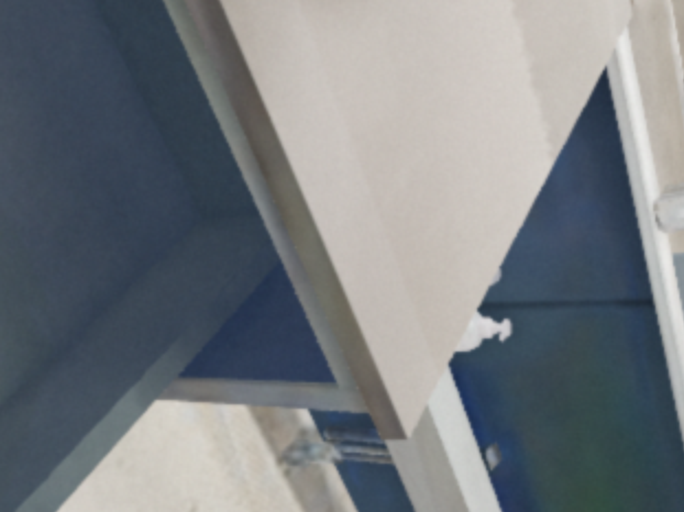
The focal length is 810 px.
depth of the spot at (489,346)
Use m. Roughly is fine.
Approx. 1.28 m

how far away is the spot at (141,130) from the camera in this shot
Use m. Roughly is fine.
Approx. 0.59 m

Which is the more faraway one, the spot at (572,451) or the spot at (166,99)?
The spot at (572,451)

